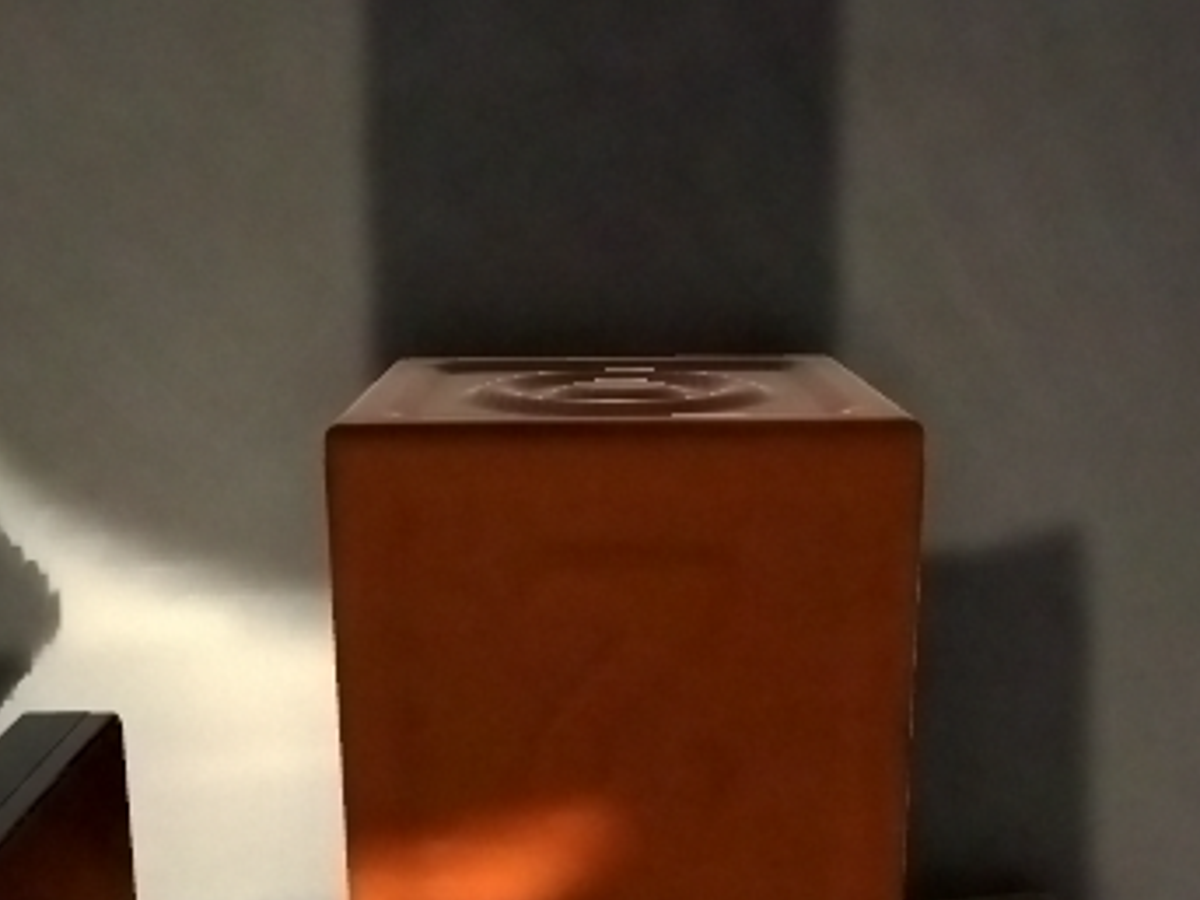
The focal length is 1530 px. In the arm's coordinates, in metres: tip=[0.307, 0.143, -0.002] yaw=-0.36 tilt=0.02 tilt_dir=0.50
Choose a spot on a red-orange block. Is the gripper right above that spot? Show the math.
Red-orange block: pixel (729, 562)
Spot straight below the gripper: (691, 696)
Gap right in the image ≈ 0.004 m
Gap up in the image ≈ 0.012 m
Image right, in the arm's axes = (cos(yaw), sin(yaw)) = (cos(-0.36), sin(-0.36)) = (0.936, -0.352)
Image up, in the arm's axes = (-sin(yaw), cos(yaw)) = (0.352, 0.936)
Move = gap right × image right + gap up × image up = 0.004 × (0.936, -0.352) + 0.012 × (0.352, 0.936) = (0.008, 0.010) m
New position = tip + move = (0.307, 0.143) + (0.008, 0.010) = (0.315, 0.153) m
Distance to move = √(0.008² + 0.010²) = 0.013 m
Lined up (within 0.02 m)? 0.013 < 0.02, so yes
